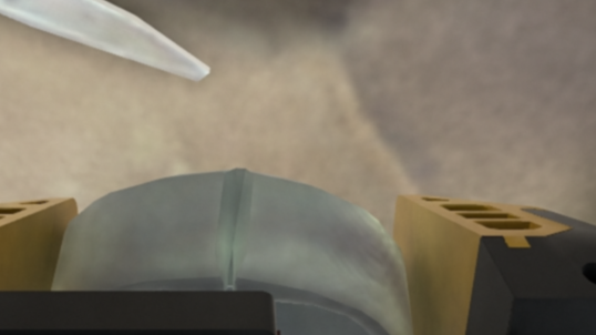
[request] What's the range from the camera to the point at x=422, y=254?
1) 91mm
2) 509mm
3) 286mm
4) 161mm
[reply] 4
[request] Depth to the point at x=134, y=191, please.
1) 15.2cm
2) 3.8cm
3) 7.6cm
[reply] 1
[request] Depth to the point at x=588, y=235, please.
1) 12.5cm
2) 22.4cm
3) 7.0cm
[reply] 1
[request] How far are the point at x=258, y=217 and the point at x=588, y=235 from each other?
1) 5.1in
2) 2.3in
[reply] 2
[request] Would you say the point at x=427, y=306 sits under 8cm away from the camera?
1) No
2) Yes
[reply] 1
